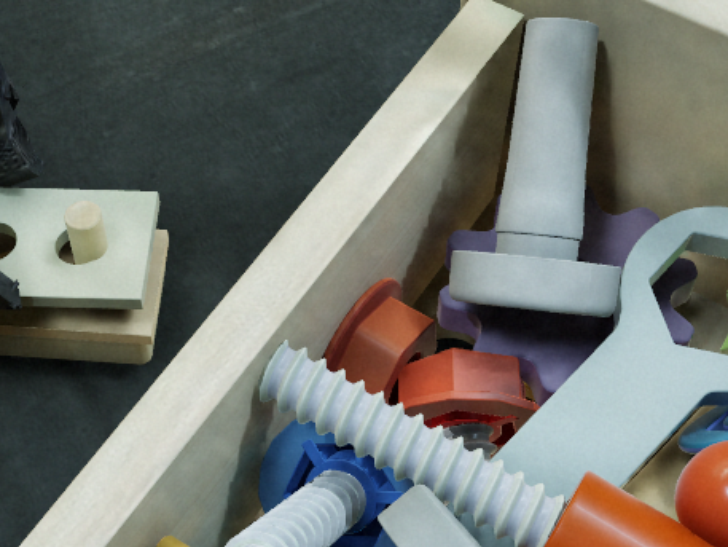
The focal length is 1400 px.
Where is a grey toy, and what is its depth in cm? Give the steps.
Location: (528, 196)
Edges: (531, 309), (563, 17)
Size in the image = sqrt((563 - 531)**2 + (309 - 17)**2) = 294 px
Physical size ~ 5.6 cm
Distance = focal length * physical size / size in the image = 1400 * 5.6 / 294 = 26.7 cm
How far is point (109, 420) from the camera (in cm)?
31.8
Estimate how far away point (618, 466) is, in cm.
25.7
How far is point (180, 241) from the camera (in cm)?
34.4
